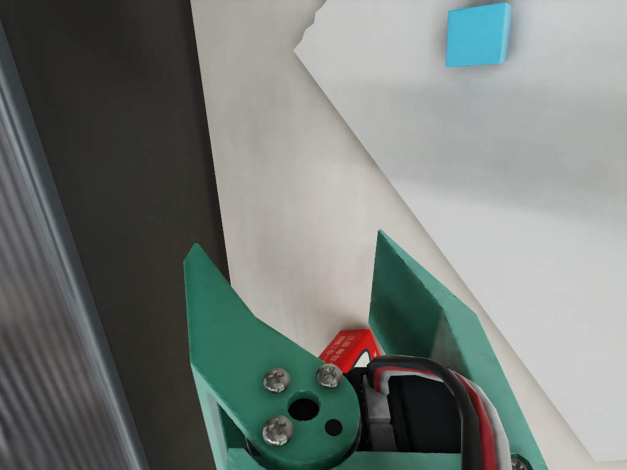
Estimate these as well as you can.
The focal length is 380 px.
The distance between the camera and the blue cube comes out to 14.5 cm.
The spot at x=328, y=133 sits 11.7 cm from the gripper's fingertips.
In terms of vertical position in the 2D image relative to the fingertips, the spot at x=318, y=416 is further down.
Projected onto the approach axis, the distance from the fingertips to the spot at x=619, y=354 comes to 1.5 cm.
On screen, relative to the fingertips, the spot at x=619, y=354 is lower.
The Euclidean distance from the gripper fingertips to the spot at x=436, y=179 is 9.0 cm.
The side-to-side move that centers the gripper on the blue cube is 5.1 cm right.
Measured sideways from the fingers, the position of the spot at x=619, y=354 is 13.6 cm right.
